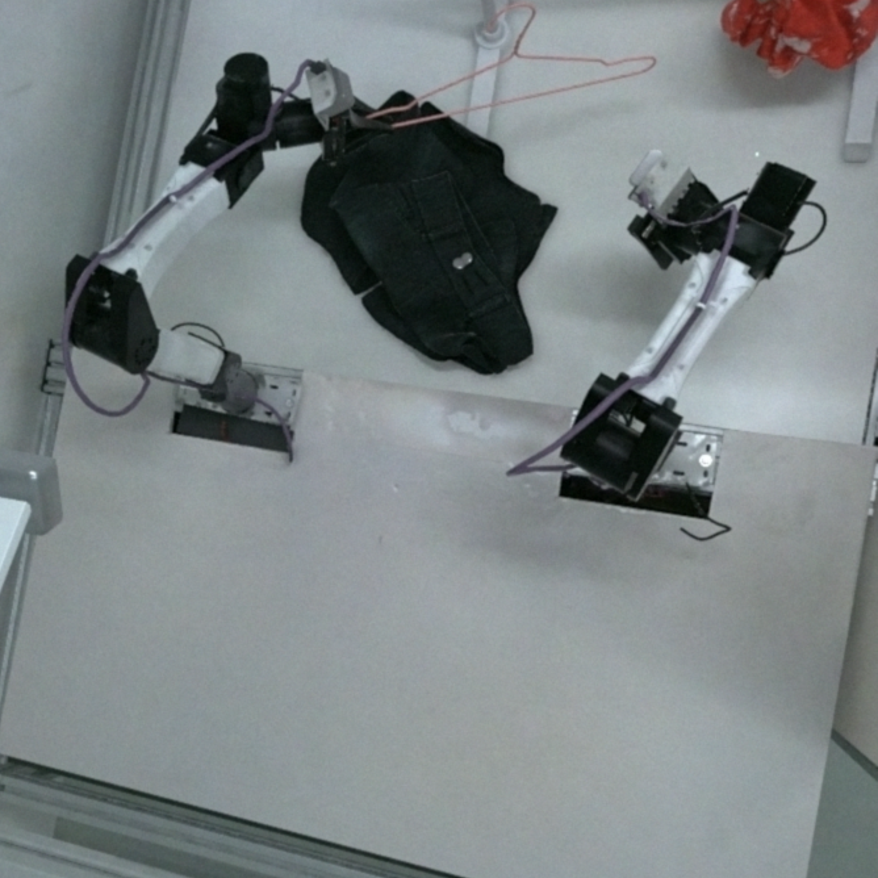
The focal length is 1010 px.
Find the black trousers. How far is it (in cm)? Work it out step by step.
Position in the image: (448, 300)
Opposite edges: (366, 310), (508, 177)
Size in pixels = sqrt((508 - 366)^2 + (310 - 177)^2) = 195 px
True size: about 28.4 cm
Distance from the camera = focal length * true size / size in pixels = 1010 * 28.4 / 195 = 147.1 cm
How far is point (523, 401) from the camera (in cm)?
146.1
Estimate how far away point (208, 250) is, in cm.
161.4
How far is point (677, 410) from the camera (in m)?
1.409
